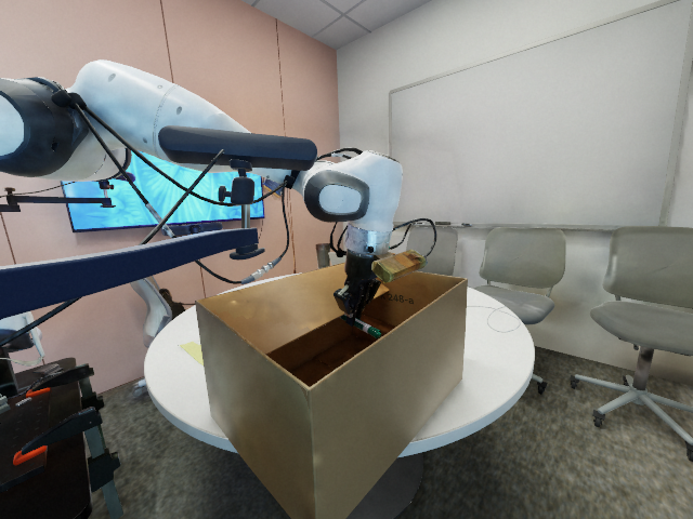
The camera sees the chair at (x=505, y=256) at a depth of 1.87 m.
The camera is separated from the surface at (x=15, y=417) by 0.52 m.
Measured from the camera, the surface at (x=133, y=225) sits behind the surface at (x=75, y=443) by 1.23 m.
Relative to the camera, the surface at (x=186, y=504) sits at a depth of 1.08 m.
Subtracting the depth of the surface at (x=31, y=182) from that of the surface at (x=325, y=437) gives -1.14 m.
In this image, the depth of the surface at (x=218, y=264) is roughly 2.19 m.
